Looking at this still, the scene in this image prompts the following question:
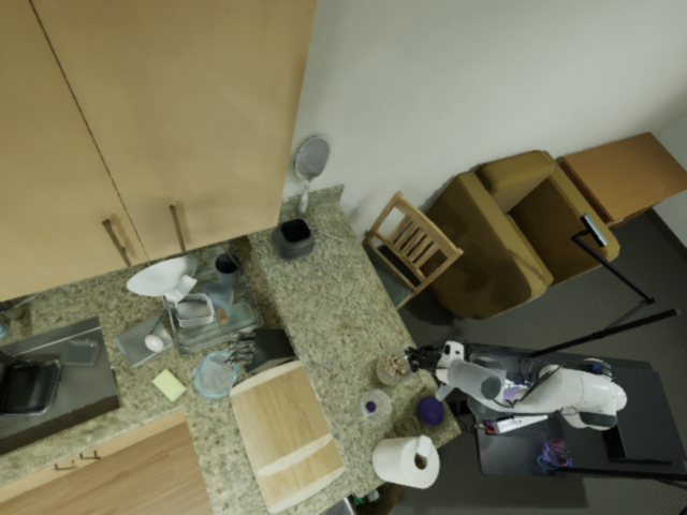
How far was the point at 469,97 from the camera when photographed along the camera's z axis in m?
1.651

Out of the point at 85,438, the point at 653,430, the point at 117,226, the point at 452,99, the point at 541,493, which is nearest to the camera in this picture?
the point at 117,226

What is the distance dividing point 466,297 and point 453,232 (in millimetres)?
457

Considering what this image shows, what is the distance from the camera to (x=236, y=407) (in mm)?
1463

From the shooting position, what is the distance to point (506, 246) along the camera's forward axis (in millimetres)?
2140

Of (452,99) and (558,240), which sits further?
(558,240)

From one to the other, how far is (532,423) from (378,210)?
139.1 centimetres

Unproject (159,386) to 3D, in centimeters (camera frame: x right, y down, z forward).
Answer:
(-70.0, 49.2, 143.6)

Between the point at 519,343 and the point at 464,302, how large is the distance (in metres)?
0.723

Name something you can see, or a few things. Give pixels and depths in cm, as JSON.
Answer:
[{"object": "dishes", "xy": [174, 274], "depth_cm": 140.3}, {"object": "wooden seat", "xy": [399, 284], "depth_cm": 216.9}, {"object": "white paper towel roll", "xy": [391, 460], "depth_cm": 122.8}, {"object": "knife block", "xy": [272, 341], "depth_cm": 149.4}]

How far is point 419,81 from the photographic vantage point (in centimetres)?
140.6

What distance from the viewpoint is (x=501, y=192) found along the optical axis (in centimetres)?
233.7

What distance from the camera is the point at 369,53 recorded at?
118.2 cm

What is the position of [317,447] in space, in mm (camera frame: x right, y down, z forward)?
(-102, 741, 1468)

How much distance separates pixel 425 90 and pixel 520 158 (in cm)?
120.7

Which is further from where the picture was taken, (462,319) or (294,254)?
(462,319)

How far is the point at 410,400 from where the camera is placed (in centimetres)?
154.5

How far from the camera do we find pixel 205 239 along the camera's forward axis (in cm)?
109.9
